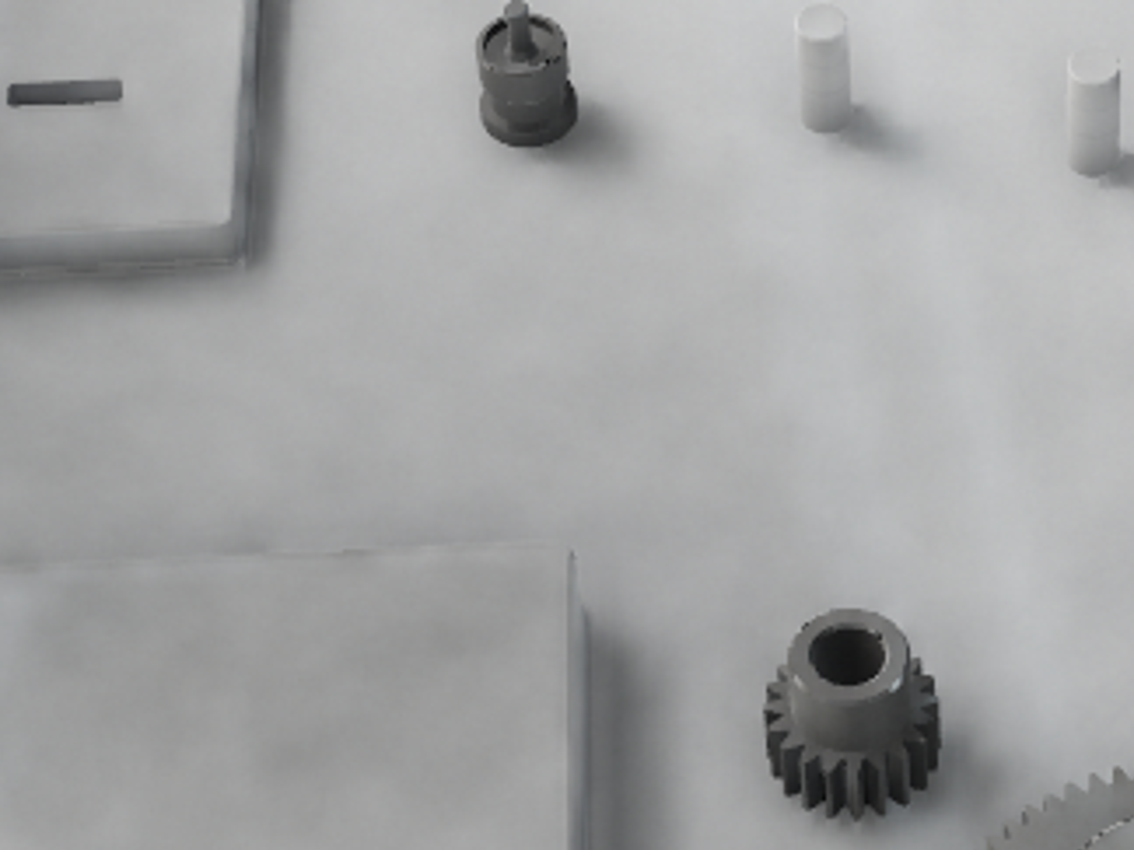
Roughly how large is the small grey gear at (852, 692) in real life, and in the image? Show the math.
Physical size ≈ 2.7 cm
Endpoints: (852, 608), (852, 817)
Apparent size = 817 - 608 = 209 px
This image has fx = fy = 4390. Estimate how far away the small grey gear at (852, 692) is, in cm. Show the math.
Distance = focal length * physical size / apparent size = 4390 * 2.7 / 209 = 56.7 cm
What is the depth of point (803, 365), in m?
0.610
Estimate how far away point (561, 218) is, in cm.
62.7
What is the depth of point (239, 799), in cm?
55.0
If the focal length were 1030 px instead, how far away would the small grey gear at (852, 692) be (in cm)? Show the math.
Distance = focal length * physical size / apparent size = 1030 * 2.7 / 209 = 13.3 cm
